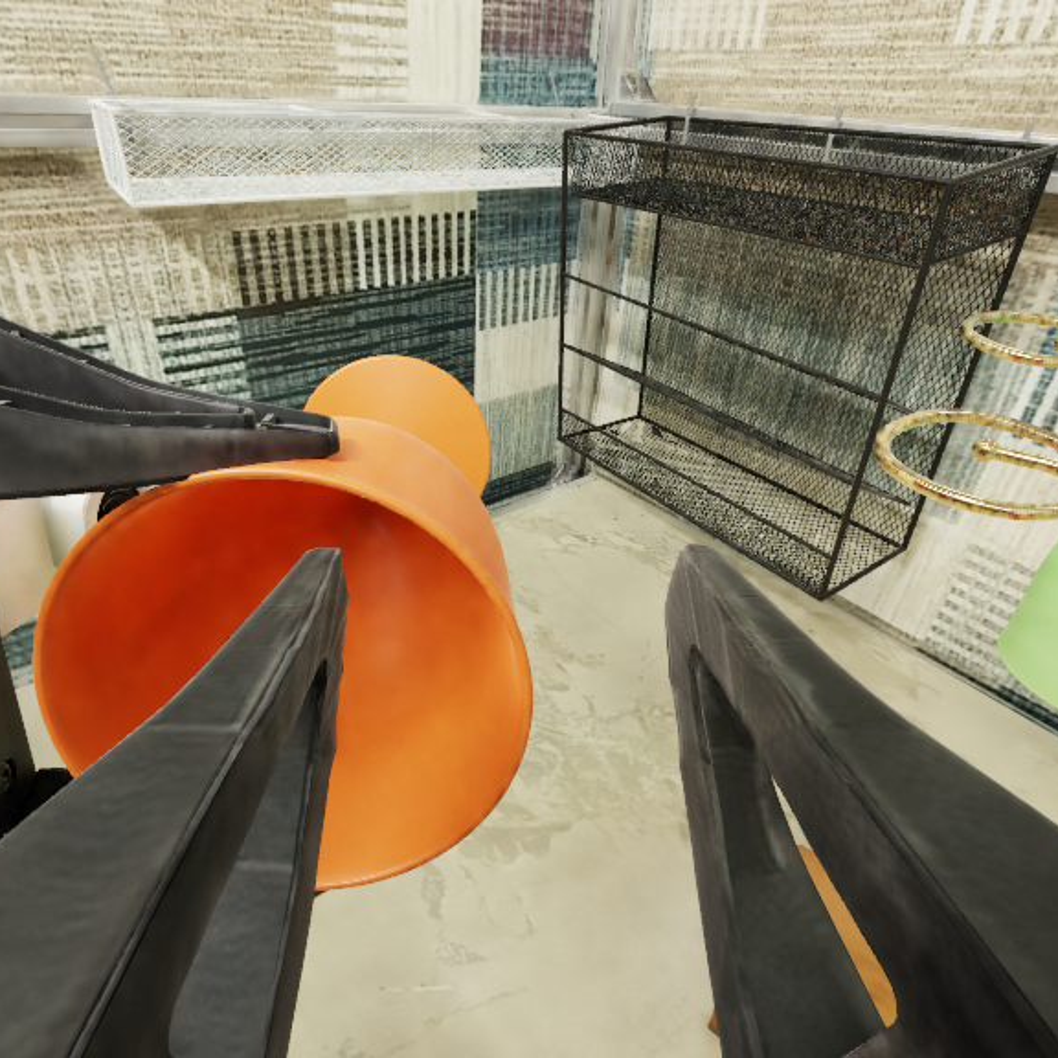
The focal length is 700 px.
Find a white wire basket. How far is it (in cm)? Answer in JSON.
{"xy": [127, 109], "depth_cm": 40.7}
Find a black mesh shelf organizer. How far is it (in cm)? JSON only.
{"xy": [1027, 210], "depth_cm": 43.8}
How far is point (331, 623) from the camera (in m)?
0.090
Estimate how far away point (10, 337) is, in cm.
11.9
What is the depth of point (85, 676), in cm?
12.7
